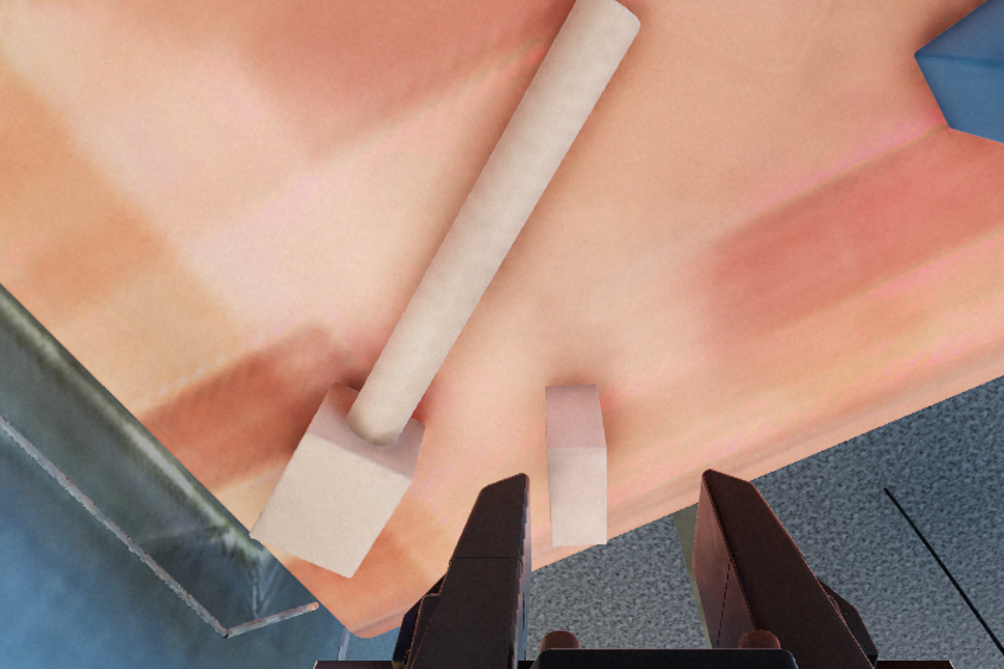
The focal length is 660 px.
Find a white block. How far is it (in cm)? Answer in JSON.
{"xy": [565, 410], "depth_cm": 16.2}
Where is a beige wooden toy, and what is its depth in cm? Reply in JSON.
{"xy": [313, 496], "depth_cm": 15.2}
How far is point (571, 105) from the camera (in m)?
0.13
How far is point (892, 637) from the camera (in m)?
0.98
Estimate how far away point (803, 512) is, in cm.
87.8
